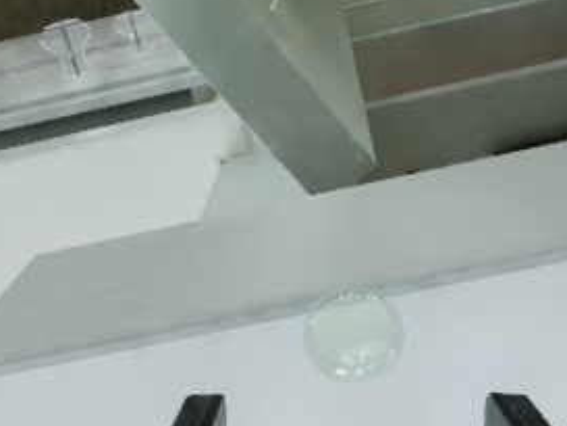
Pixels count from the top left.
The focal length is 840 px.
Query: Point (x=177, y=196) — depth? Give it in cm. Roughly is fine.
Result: 38 centimeters.
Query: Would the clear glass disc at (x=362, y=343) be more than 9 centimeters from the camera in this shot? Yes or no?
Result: yes
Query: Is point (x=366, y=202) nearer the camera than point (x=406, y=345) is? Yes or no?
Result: no
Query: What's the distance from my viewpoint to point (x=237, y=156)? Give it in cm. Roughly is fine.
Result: Maybe 37 centimeters.
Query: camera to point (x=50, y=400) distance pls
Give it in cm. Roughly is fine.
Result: Around 17 centimeters.
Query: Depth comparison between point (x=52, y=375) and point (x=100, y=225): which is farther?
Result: Farther: point (x=100, y=225)
